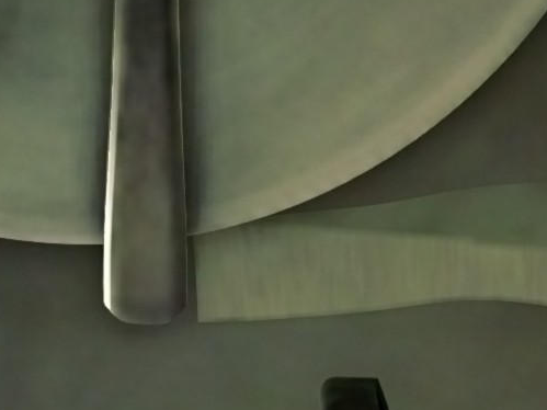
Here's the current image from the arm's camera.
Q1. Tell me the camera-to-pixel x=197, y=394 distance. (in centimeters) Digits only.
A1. 28.4

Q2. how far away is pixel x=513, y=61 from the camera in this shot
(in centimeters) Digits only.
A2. 25.6

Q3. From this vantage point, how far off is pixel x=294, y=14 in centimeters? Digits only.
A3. 23.9

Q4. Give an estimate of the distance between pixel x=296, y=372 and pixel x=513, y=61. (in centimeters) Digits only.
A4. 8.1

